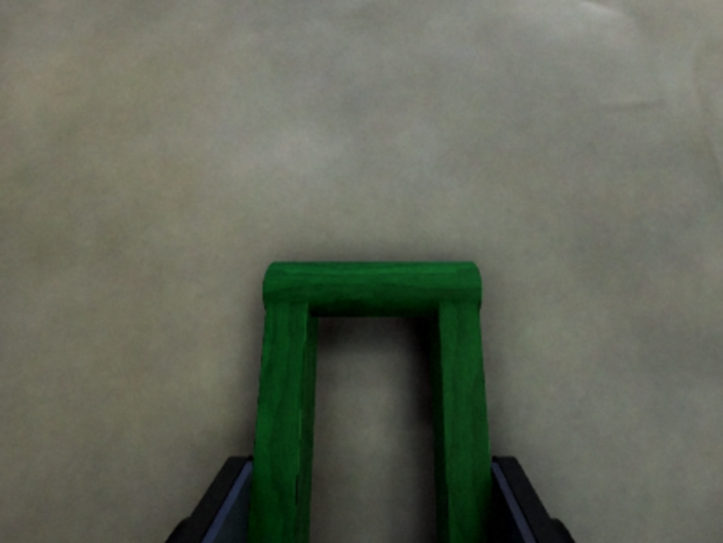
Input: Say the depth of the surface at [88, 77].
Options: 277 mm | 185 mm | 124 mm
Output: 124 mm
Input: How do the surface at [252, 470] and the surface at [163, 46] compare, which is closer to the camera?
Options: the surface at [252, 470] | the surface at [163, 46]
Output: the surface at [252, 470]
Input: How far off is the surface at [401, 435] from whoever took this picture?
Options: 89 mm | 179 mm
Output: 89 mm
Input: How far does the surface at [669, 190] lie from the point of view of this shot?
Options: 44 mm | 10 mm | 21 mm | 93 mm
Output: 93 mm
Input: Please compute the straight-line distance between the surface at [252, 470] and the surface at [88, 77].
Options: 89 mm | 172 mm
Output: 172 mm
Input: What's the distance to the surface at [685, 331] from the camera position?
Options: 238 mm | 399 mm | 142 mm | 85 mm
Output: 85 mm
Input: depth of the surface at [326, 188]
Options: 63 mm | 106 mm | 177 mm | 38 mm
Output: 106 mm
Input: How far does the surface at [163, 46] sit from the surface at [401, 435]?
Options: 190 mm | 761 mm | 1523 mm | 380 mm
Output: 190 mm
